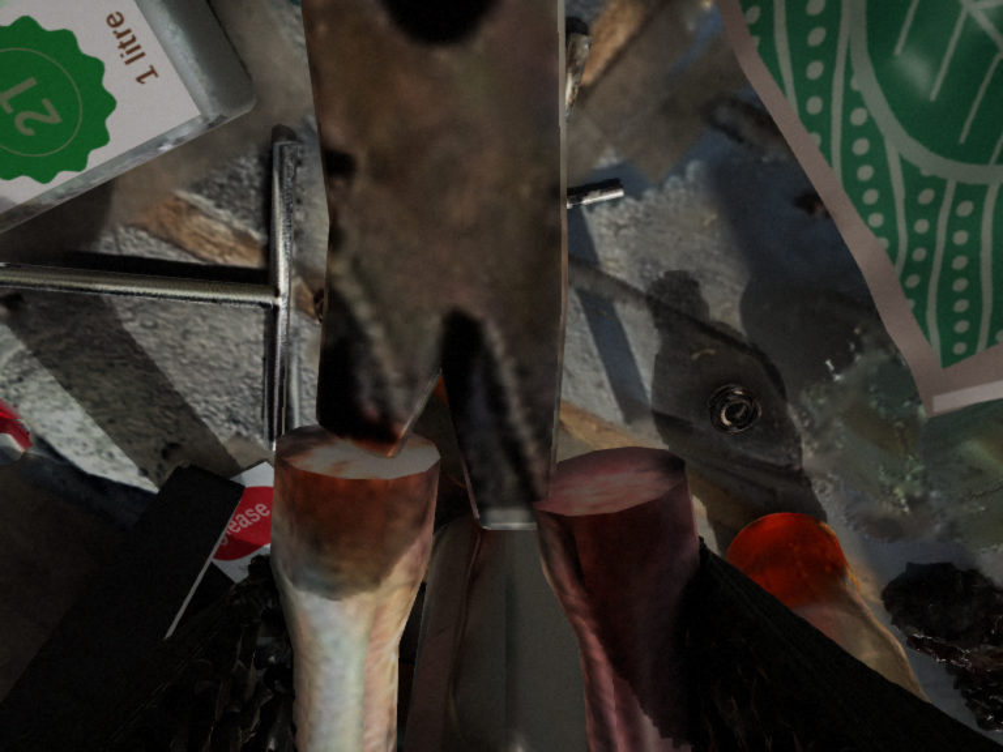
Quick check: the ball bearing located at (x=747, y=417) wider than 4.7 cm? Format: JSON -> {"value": false}
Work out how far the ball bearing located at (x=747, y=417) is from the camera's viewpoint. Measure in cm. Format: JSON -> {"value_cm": 42.3}
